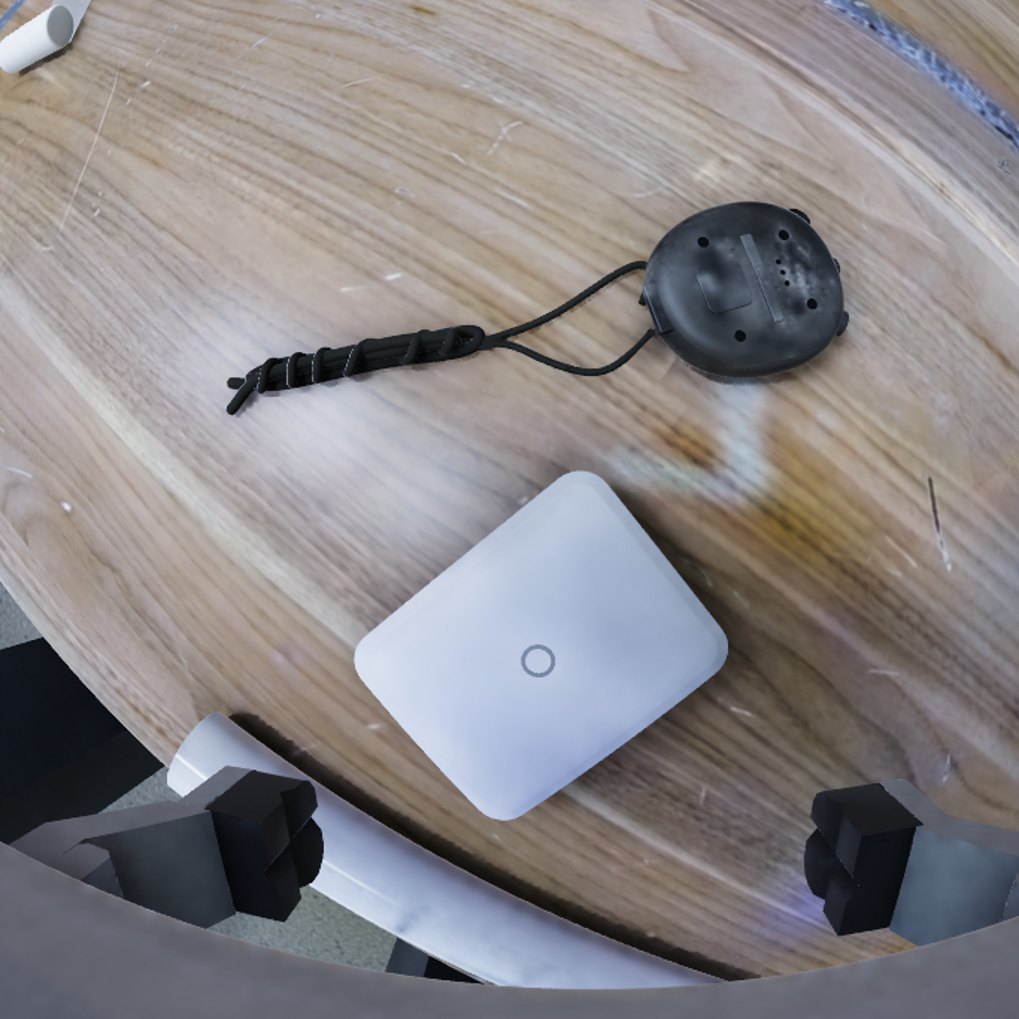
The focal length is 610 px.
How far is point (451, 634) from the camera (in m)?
0.18
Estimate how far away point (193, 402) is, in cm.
19.8
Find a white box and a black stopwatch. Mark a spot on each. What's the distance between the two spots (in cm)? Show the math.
White box: pixel (549, 655), depth ≈ 17.7 cm
Black stopwatch: pixel (700, 302), depth ≈ 18.4 cm
Difference in the image plane ≈ 12.0 cm
Depth difference = 18.4 - 17.7 = 0.7 cm
Distance = √(difference in the image plane² + depth difference²) = √(12.0² + 0.7²) = 12.0 cm
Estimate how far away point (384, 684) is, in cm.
17.6
